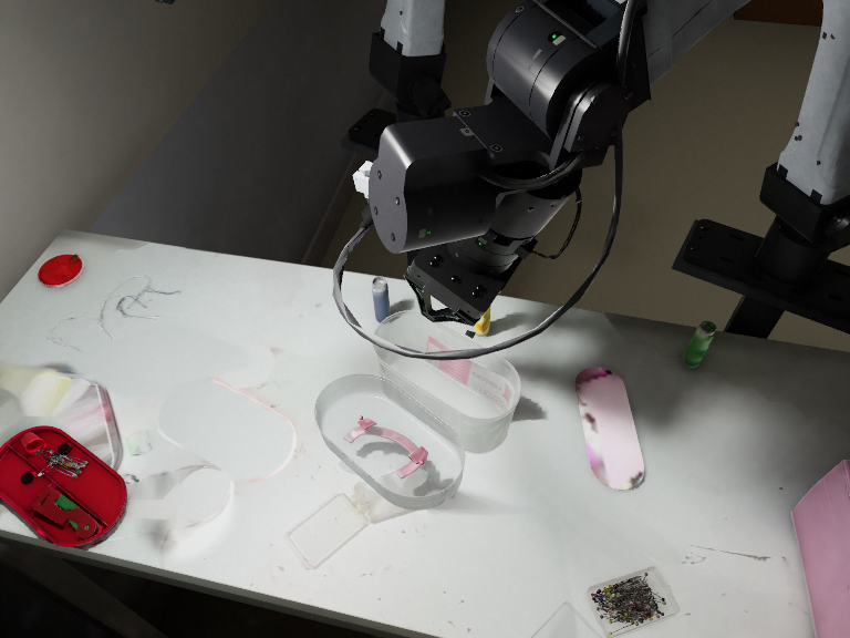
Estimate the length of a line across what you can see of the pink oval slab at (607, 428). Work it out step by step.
Real size ≈ 5.0 cm
Edges: (584, 434), (634, 422)
Size in the image = √((634 - 584)² + (434 - 422)²) = 51 px
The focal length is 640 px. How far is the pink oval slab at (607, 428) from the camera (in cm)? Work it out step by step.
Distance from the camera = focal length · real size / size in the image = 640 · 5.0 / 51 = 62.7 cm
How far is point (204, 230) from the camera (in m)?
1.200
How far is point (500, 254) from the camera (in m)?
0.447
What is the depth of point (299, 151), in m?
1.583
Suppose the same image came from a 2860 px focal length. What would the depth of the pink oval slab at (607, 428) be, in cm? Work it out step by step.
Distance from the camera = focal length · real size / size in the image = 2860 · 5.0 / 51 = 280.4 cm
